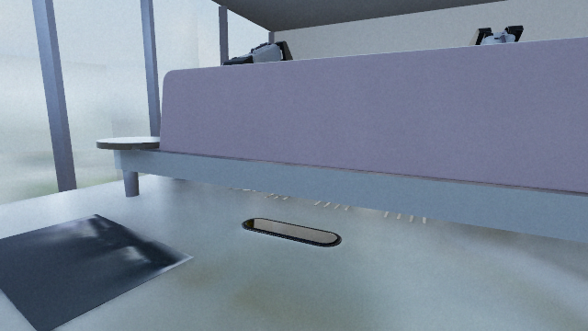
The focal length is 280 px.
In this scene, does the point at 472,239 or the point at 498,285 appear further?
the point at 472,239

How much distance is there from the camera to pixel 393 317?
1.046 feet

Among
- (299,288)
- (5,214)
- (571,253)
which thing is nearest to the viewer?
(299,288)

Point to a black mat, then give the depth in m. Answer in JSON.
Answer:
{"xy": [50, 298], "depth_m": 0.340}

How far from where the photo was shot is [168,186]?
88.4 centimetres

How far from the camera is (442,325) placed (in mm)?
307

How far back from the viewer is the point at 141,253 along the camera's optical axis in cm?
45.1

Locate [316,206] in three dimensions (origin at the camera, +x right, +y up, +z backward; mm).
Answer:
(57, -104, -707)

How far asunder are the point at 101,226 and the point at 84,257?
0.127 metres

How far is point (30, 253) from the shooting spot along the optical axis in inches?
17.35

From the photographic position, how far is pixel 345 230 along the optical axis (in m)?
0.561

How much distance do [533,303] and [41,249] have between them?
71.7cm

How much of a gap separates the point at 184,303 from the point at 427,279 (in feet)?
1.074

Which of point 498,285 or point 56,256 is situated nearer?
point 498,285

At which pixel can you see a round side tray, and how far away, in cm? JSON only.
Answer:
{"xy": [123, 145], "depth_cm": 62.9}

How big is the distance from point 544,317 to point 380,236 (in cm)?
24.8

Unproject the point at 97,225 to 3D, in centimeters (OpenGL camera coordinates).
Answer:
(-38.8, -11.9, -55.0)

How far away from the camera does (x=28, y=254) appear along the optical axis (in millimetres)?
438

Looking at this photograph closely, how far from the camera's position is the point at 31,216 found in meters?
0.612
